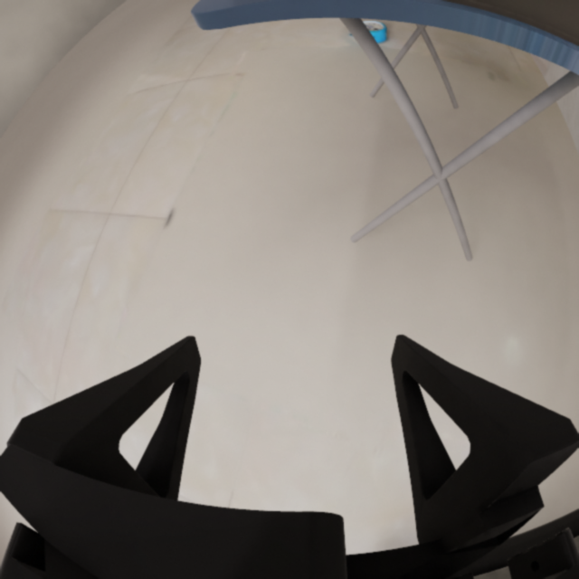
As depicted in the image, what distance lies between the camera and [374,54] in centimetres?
18.2

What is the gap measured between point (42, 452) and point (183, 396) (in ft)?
0.211

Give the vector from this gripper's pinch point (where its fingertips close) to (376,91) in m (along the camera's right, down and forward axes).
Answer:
(0.223, -0.534, 0.513)

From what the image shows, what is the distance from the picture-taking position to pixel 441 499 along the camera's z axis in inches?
2.48

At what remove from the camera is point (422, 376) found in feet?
0.279

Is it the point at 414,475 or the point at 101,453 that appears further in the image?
the point at 414,475

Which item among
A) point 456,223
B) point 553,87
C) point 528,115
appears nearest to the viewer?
point 553,87

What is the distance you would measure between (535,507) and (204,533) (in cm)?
7.3

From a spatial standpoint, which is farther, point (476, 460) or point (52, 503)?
point (476, 460)

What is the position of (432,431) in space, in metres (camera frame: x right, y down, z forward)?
(0.051, 0.050, 0.088)

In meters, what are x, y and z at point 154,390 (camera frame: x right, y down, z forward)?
(-0.040, 0.030, 0.078)

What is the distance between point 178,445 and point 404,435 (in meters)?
0.082

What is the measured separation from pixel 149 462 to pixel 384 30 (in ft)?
3.794

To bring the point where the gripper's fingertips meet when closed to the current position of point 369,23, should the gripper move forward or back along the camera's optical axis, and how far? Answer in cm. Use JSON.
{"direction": "forward", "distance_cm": 60.0}

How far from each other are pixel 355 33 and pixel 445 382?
24.3cm

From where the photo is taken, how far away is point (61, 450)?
3.9 centimetres

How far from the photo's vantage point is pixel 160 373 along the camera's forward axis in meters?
0.083

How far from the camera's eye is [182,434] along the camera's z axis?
94mm

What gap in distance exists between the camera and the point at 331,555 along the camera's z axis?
0.029 meters

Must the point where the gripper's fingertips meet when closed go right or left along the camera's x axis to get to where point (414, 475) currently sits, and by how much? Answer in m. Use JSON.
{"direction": "right", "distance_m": 0.041}

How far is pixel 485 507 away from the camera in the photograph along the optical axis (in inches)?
1.75

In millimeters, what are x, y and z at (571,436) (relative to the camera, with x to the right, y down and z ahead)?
(57, 30, 35)

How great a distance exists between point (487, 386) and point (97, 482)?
0.087 metres

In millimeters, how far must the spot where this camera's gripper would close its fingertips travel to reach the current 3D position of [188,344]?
41

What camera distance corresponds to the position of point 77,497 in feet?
0.107

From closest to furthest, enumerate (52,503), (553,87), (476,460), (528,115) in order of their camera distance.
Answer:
(52,503) → (476,460) → (553,87) → (528,115)

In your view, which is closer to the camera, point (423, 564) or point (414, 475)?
point (423, 564)
